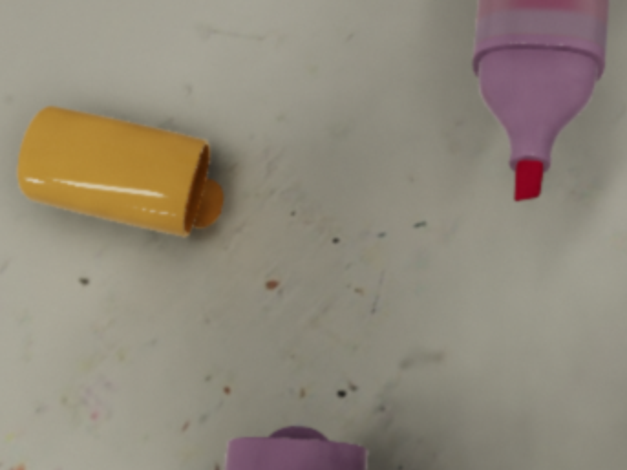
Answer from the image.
**Question:** So how far is the yellow orange pen cap at pixel [138, 163] from point [141, 330]? In metres, please. Roughly is fine.
**Answer:** 0.04 metres.

**Question:** What distance is the yellow orange pen cap at pixel [138, 163] from the camera at?
[A] 0.45 metres
[B] 0.09 metres
[C] 0.04 metres
[D] 0.21 metres
**Answer:** [D]

**Question:** At what distance from the camera does point [141, 330] appear?
[A] 0.21 metres
[B] 0.41 metres
**Answer:** [A]

